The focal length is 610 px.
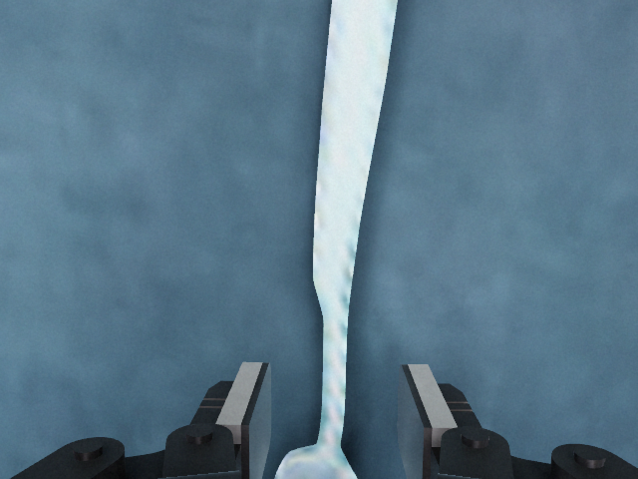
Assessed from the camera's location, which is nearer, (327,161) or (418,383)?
(418,383)

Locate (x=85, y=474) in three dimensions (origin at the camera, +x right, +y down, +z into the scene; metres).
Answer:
(-0.038, 0.038, 0.100)

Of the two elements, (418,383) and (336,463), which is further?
(336,463)

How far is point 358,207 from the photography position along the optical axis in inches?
6.78

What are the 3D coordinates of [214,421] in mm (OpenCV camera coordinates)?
(-22, 38, 130)

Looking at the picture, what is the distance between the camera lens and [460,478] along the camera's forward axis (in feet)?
0.297

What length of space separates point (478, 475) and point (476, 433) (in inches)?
0.46

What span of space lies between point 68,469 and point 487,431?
0.244 ft

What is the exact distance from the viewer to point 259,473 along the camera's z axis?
0.449 feet

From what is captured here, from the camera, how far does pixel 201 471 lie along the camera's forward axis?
10.1 cm

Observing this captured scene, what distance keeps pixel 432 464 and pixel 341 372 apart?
61 millimetres

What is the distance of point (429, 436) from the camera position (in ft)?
0.391

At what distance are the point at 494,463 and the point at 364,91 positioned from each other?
4.00 inches

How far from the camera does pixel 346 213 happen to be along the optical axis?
173 mm

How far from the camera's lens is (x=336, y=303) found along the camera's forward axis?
0.578 feet

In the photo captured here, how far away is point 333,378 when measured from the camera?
0.177 meters
